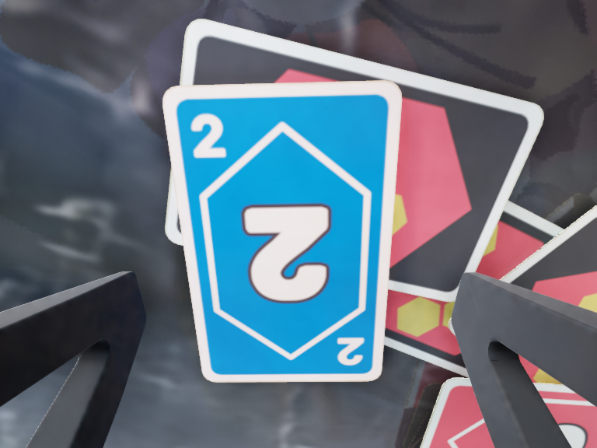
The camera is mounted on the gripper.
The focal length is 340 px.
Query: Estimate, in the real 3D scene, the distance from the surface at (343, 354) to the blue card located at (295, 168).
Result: About 58 millimetres
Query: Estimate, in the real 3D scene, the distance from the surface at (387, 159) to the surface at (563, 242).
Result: About 58 millimetres
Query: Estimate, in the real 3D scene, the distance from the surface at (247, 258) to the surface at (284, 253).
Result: About 10 millimetres
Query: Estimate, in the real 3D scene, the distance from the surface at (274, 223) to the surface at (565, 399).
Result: About 111 millimetres
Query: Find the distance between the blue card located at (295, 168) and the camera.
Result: About 83 millimetres
